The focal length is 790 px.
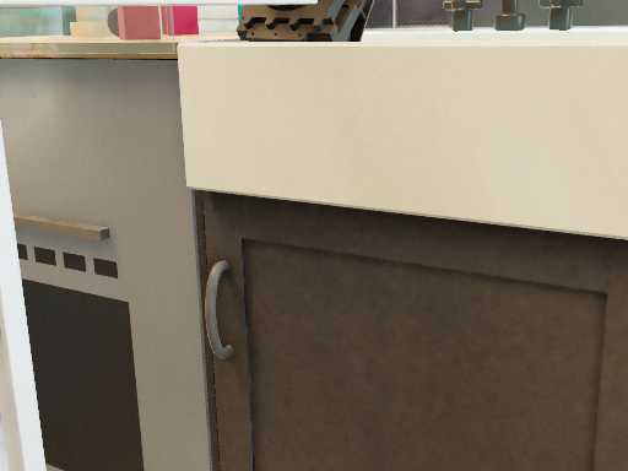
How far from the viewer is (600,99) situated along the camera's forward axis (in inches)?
16.76

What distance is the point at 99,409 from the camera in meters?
0.747

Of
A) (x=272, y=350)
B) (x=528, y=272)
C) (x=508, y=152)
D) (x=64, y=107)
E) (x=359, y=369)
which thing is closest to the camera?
(x=508, y=152)

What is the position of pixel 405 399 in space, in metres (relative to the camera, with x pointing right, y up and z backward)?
(0.065, -0.116, -0.564)

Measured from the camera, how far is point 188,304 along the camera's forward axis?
2.145ft

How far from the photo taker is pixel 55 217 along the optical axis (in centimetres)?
71.4

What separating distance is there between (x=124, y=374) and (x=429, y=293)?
321 mm

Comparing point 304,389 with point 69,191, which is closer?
point 304,389

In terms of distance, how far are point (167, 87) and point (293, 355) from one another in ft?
0.743

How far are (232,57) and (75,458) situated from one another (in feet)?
1.496

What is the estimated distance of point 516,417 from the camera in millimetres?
521

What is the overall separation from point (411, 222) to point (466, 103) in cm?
9.4

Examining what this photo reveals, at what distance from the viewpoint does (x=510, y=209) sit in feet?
1.531

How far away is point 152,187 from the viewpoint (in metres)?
0.643

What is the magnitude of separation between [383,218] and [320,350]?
0.121 metres

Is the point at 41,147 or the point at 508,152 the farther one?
the point at 41,147

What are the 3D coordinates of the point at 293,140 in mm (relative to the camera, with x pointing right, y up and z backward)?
(-14, 64, -535)

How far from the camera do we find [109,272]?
2.276 feet

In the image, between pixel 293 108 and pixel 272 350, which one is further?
pixel 272 350

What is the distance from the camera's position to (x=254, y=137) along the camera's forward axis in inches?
21.71

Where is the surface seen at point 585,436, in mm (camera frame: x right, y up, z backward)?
(171, -126, -499)

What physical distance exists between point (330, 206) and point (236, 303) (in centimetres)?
12.3

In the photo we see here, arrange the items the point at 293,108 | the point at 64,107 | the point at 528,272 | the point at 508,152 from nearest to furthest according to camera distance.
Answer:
1. the point at 508,152
2. the point at 528,272
3. the point at 293,108
4. the point at 64,107
